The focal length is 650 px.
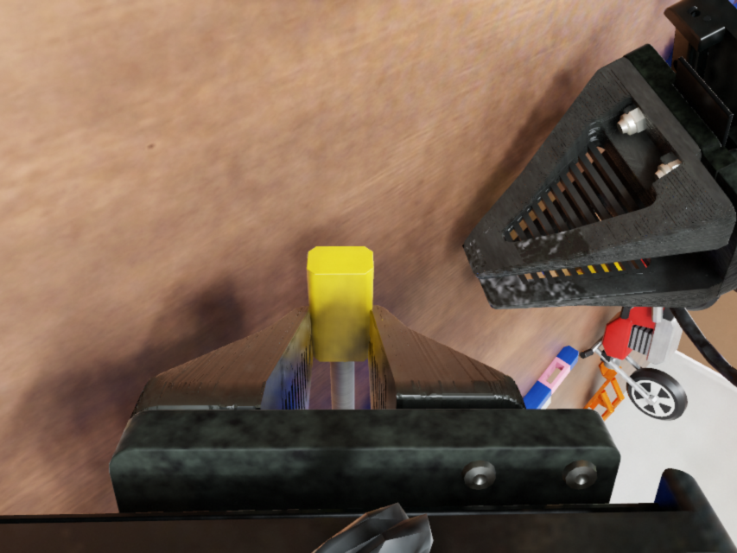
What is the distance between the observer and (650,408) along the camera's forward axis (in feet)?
1.77

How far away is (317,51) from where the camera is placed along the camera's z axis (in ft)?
0.49

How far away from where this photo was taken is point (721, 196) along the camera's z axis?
184mm

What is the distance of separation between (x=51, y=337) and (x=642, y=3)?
259 mm

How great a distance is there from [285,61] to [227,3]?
0.02 metres

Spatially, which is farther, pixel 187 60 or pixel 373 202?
pixel 373 202

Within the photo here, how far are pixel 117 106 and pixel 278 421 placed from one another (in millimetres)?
67

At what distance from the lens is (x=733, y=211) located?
183 mm

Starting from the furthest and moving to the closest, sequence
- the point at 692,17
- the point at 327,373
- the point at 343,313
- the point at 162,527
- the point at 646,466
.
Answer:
1. the point at 646,466
2. the point at 327,373
3. the point at 692,17
4. the point at 343,313
5. the point at 162,527

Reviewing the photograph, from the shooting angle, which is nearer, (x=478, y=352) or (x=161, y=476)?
(x=161, y=476)

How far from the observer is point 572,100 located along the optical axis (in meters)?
0.27

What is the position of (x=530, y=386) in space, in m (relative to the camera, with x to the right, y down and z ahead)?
(0.118, 0.080, 0.474)

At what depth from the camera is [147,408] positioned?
9.4 centimetres

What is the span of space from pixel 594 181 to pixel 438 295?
0.262 ft

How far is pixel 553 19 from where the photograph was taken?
223 mm

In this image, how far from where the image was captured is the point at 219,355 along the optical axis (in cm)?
11.6

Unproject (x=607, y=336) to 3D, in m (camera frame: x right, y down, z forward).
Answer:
(0.194, 0.049, 0.529)
